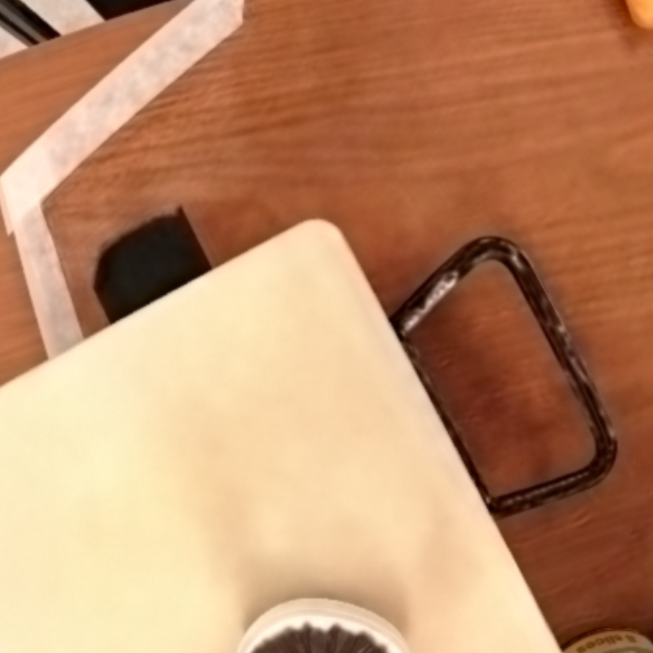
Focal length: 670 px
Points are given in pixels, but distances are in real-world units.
The direct distance between the point at (370, 176) and the point at (644, 392) works out to 14.8 cm.
Comparing the point at (150, 627) and the point at (370, 176), the more distant object is the point at (370, 176).
From the camera, the point at (644, 392) is more distant than the point at (316, 274) by 10.2 cm.
